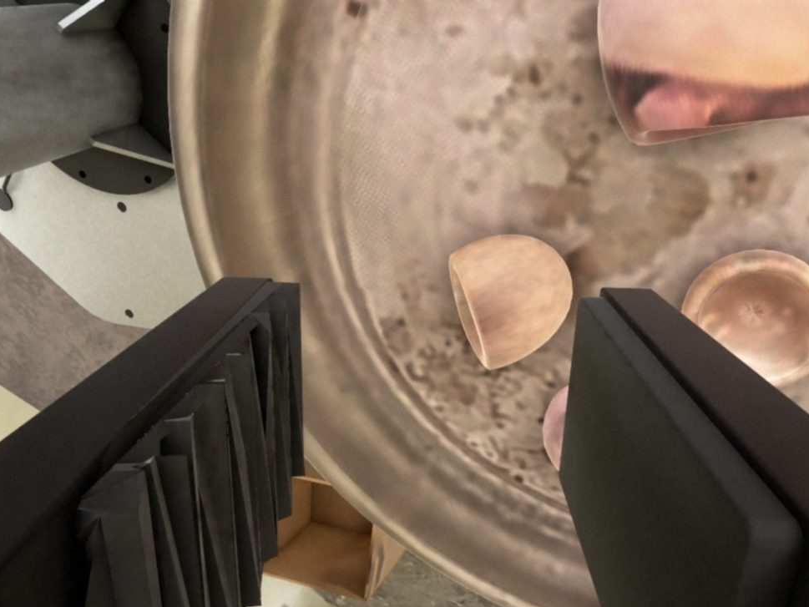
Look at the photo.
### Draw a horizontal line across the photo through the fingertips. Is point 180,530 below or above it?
Below

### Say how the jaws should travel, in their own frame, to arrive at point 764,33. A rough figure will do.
Right: 5 cm, up: 5 cm and forward: 3 cm

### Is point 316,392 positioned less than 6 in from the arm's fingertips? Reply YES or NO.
YES

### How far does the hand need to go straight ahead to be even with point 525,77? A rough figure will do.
8 cm

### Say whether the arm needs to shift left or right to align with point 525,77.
Right

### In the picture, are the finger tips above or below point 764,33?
Below

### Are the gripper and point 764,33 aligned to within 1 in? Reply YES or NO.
NO

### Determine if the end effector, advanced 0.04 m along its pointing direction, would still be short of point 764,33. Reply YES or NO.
NO

